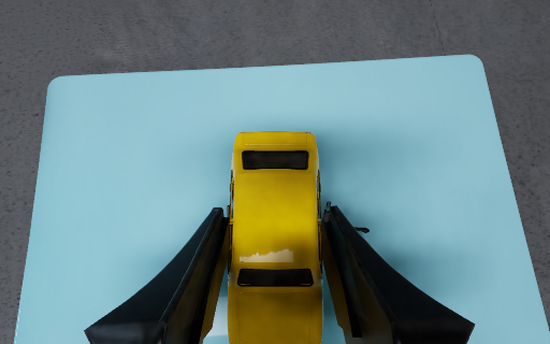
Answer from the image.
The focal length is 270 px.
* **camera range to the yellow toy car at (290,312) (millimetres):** 119
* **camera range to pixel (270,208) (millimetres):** 112
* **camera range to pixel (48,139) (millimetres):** 172
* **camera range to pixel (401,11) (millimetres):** 314
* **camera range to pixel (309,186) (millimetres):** 116
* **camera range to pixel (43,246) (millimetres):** 158
